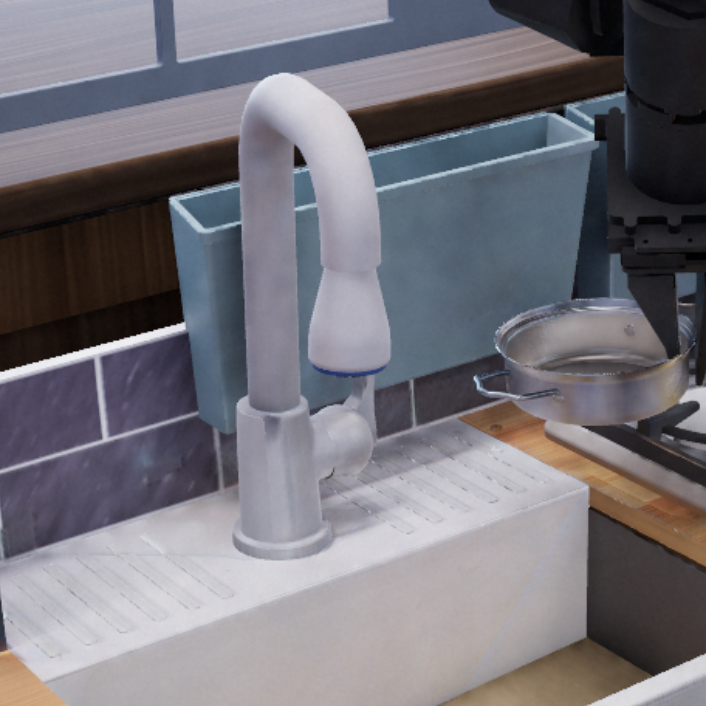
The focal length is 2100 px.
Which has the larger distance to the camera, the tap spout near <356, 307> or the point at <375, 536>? The point at <375, 536>
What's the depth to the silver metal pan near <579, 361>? Roughly 107.1 centimeters
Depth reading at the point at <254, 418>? Roughly 101.9 centimeters
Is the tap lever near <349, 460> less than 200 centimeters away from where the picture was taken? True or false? True
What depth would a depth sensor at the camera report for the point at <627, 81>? Roughly 94.2 centimeters
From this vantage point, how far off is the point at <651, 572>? Roughly 107.8 centimeters
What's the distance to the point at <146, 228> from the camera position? Roughly 119.7 centimeters
